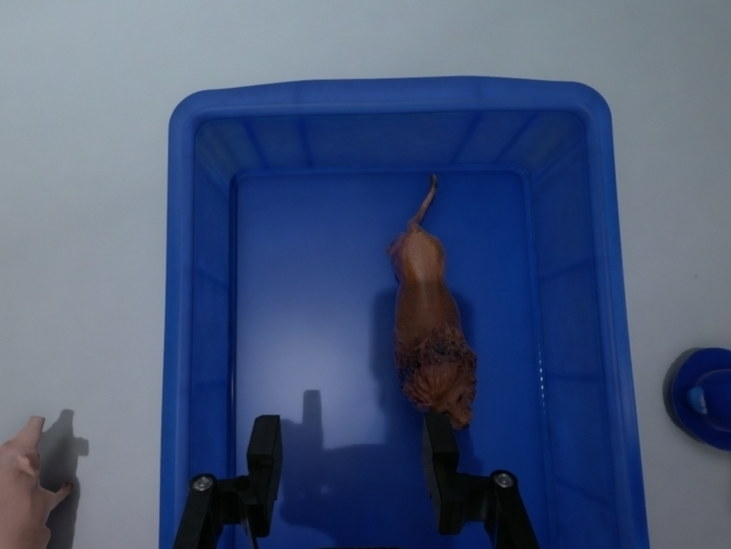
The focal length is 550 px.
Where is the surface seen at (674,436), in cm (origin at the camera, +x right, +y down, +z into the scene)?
(15.4, 8.1, 27.9)

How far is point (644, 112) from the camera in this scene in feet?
1.007

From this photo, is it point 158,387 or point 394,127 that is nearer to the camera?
point 394,127

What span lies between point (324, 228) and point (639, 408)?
7.24 inches

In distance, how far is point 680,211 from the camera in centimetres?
29.8

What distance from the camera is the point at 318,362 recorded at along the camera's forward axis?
0.905 feet

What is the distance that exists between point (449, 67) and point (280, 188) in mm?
117

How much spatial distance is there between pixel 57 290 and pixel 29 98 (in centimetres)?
11.0

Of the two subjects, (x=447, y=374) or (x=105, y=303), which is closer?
(x=447, y=374)

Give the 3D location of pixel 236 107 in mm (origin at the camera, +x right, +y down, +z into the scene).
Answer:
(-52, -68, 221)

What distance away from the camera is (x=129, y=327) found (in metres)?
0.279

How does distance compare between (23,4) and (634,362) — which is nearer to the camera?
(634,362)

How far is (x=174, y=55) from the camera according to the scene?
304 mm

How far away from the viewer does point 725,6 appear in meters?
0.319

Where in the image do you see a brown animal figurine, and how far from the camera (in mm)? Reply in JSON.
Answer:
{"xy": [442, 360], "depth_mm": 208}

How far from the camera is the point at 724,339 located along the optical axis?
11.32 inches

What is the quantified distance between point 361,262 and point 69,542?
0.652ft

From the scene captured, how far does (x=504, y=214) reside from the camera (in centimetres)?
29.1
